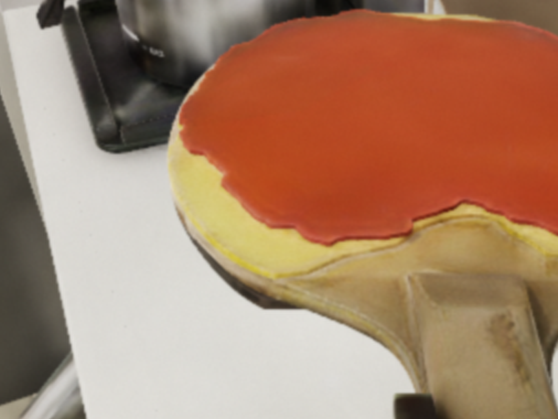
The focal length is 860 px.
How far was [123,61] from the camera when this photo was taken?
74.2 cm

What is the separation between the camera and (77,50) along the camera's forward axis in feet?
2.422

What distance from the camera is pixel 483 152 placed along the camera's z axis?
0.237 meters

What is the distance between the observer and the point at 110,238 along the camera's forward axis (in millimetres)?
601

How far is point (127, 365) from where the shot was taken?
0.520 metres

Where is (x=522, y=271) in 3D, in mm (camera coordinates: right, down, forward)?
(57, 15, 200)

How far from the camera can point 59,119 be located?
0.705m

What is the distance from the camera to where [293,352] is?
52.0 cm

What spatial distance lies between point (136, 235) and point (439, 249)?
0.419 meters

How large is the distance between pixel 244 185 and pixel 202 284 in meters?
0.347

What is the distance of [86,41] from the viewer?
754 millimetres

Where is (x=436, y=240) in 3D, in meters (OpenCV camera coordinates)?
(0.039, 0.008, 0.209)

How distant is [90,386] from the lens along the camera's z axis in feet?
1.673

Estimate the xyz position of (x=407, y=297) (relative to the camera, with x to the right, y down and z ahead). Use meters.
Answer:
(0.029, 0.020, 0.193)

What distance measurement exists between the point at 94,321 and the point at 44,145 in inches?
7.51
